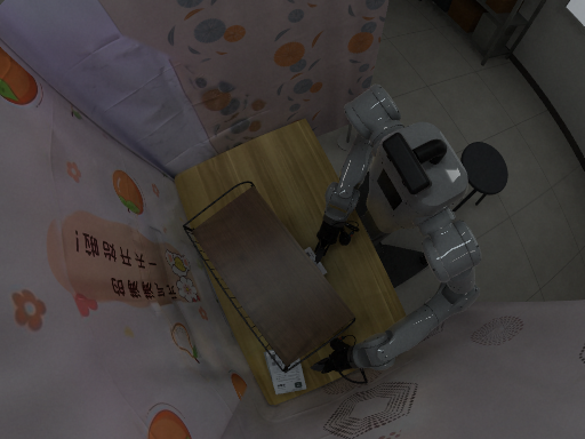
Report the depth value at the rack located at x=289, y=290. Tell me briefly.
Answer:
Somewhere near 640 millimeters.
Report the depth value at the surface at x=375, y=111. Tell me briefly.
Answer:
About 674 millimeters.
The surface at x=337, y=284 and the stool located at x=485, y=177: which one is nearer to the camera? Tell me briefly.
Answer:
The nearer one is the surface at x=337, y=284.
